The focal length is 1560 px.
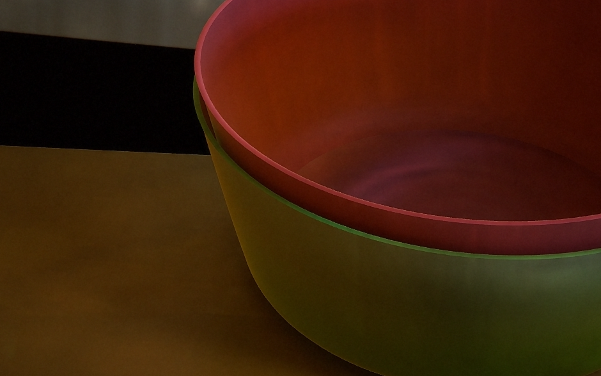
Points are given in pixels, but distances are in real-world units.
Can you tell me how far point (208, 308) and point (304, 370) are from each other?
29mm

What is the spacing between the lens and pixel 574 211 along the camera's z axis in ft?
1.212

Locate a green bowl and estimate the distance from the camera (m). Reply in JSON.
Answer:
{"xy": [412, 332], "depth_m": 0.310}

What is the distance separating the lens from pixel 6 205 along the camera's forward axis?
1.241 feet

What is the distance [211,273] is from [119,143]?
10.04 inches

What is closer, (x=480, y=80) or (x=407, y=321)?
(x=407, y=321)

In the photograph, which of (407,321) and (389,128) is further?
(389,128)

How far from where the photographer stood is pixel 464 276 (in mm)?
295

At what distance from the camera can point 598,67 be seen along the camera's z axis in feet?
1.250

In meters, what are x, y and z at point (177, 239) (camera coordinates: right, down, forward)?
(-0.029, 0.012, 0.371)

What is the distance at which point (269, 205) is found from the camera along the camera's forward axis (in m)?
0.307

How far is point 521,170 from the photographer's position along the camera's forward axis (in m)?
0.383

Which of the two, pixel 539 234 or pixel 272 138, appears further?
pixel 272 138

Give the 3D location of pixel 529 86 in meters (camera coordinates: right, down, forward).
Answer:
(0.057, -0.025, 0.392)

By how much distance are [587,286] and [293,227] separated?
58mm

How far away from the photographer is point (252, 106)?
0.367 m

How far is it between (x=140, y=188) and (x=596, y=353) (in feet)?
0.410

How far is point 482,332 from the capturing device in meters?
0.307
